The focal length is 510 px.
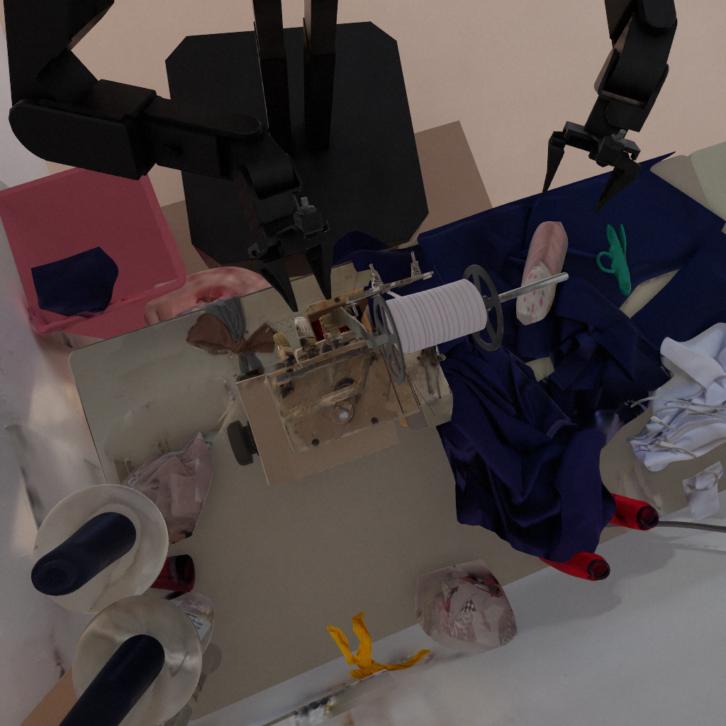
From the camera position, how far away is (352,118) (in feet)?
4.386

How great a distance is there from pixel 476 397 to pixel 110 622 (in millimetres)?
494

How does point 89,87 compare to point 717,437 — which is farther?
point 717,437

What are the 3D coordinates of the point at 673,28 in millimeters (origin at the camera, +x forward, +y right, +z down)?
(658, 399, -430)

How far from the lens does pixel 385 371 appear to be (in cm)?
59.5

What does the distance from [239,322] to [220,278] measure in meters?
0.407

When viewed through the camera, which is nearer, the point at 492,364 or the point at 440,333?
the point at 440,333

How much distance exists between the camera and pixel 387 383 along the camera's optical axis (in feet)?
1.949

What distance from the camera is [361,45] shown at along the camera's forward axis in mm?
1361

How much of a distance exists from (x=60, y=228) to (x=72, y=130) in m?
0.742

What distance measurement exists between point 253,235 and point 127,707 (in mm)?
1046

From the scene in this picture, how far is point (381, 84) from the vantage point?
135.5 cm

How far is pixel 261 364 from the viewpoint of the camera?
30.75 inches

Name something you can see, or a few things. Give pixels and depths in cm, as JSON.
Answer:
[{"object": "navy fabric", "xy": [95, 274], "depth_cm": 104.9}, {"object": "navy thread cone", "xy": [113, 685], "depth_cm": 42.6}, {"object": "plastic bag", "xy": [459, 598], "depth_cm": 68.9}, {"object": "brown cloth bow", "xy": [205, 331], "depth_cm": 77.0}, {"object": "overlock machine", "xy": [310, 407], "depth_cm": 58.1}]

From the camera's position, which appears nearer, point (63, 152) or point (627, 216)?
point (63, 152)

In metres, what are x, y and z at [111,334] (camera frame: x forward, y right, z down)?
(1.377, -0.675, -0.077)

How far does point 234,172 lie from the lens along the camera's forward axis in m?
0.662

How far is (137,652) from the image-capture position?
1.554 ft
